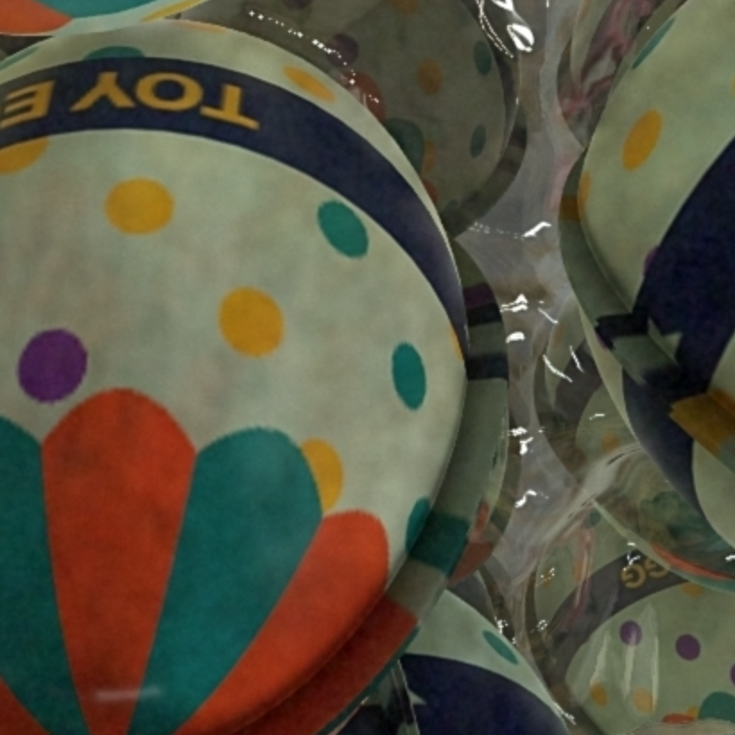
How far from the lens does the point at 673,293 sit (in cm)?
7.6

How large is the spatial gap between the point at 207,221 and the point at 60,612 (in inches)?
0.91

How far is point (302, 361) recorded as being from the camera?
60 mm

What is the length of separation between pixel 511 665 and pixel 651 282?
0.040 m

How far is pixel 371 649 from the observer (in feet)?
0.196

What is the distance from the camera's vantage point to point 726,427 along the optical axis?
2.84 inches

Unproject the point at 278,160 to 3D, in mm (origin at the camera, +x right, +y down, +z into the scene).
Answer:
(-6, -13, 68)

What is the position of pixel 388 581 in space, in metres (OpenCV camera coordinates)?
(0.001, 0.013, 0.063)

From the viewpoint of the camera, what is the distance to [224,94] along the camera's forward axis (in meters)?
0.070

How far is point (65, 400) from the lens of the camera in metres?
0.055

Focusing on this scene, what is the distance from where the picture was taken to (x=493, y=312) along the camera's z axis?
0.277 feet

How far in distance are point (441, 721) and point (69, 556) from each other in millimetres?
44

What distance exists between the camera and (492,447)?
0.072m

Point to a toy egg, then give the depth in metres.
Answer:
(255, 493), 0.056 metres
